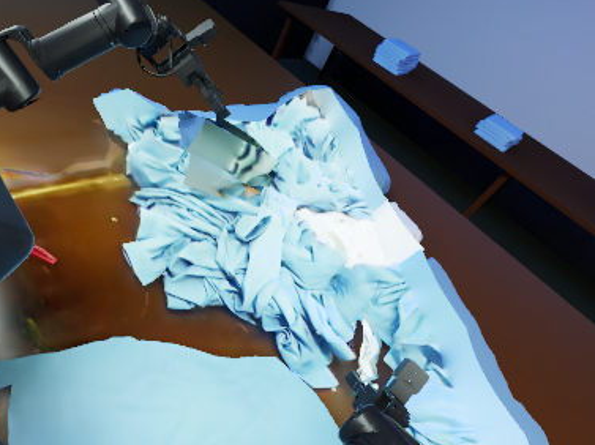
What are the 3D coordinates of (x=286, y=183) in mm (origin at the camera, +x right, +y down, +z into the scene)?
(-39, -126, 1232)

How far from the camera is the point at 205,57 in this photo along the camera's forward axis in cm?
200.4

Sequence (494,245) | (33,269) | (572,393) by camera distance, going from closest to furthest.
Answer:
(33,269)
(572,393)
(494,245)

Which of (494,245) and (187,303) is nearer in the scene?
(187,303)

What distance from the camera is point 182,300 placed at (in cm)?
92.8

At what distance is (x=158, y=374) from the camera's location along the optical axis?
0.80 metres

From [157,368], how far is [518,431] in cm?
78.8

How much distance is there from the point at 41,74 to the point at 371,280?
1.35m

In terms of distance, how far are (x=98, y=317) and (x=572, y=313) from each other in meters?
1.86

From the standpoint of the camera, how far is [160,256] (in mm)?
981

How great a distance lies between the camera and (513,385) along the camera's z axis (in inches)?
50.98

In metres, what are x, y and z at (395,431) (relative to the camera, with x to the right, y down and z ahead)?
(0.143, 0.310, 0.619)

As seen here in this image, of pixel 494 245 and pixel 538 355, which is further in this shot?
pixel 494 245

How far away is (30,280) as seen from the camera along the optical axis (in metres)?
0.82

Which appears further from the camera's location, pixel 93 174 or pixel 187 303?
pixel 93 174

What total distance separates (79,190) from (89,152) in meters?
0.18

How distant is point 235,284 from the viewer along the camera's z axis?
975 millimetres

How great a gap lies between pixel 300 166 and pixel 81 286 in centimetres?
76.3

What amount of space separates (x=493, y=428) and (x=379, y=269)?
1.444 feet

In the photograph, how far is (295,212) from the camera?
1.21 metres

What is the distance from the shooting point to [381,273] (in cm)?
116.4

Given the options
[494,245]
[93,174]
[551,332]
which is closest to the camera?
[93,174]

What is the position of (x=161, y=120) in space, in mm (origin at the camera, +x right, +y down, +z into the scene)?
(-458, -343, 1244)
